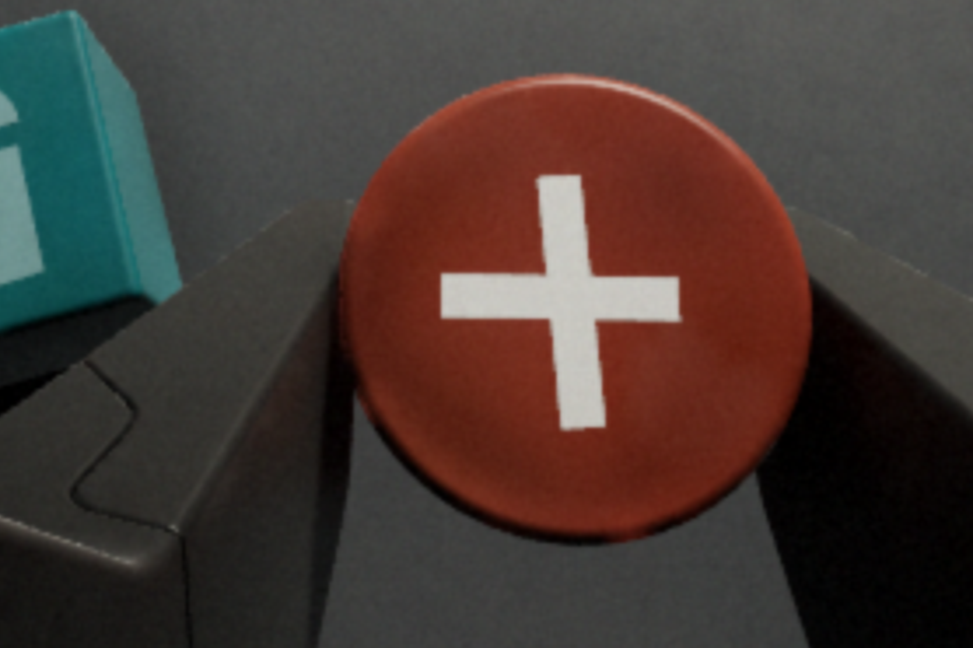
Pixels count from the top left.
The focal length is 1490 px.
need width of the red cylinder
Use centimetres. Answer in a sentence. I'd estimate 3 centimetres.
